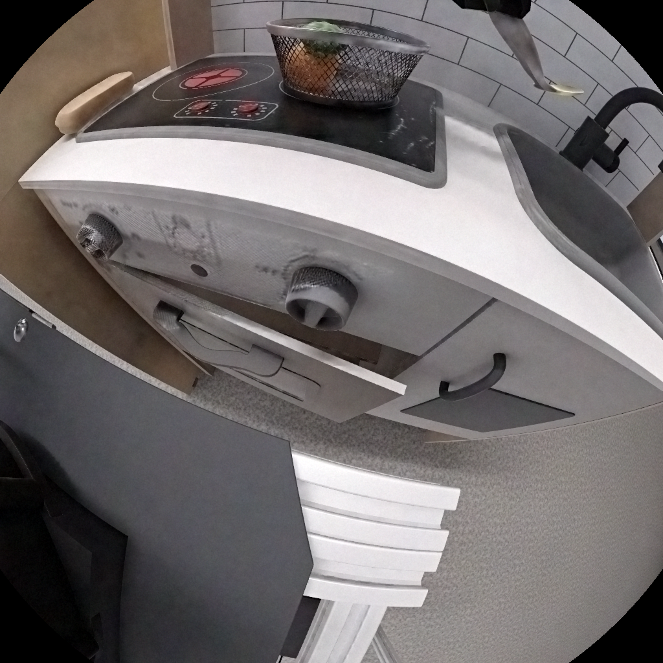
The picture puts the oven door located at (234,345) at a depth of 0.267 meters.
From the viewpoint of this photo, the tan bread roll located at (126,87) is 0.143 meters away.
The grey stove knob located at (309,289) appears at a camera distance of 0.139 meters.
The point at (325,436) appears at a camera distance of 0.709 meters.
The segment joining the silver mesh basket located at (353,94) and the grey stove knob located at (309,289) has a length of 0.147 meters.
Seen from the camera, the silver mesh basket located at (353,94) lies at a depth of 0.146 meters.
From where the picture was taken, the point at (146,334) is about 0.416 meters away.
